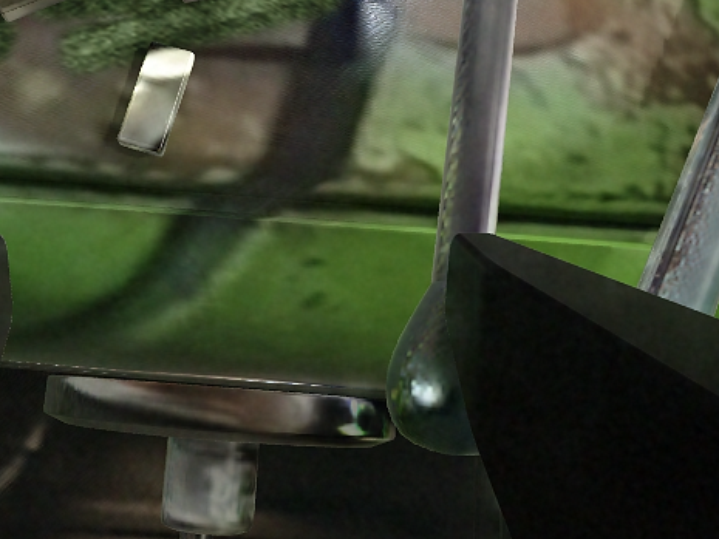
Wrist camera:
Prompt: Can you confirm the jaws are lined up with the small shiny metal block to within 40 millimeters?
Response: Yes

Prompt: How much space is there between your fingertips and the spot at pixel (x=245, y=507)?
Response: My estimate: 316 millimeters.

Prompt: Ignoring left-right and up-down, how far ahead of the fingers along the gripper's axis is the metal machine control at (x=198, y=501)?
Response: Looks like 223 millimeters.

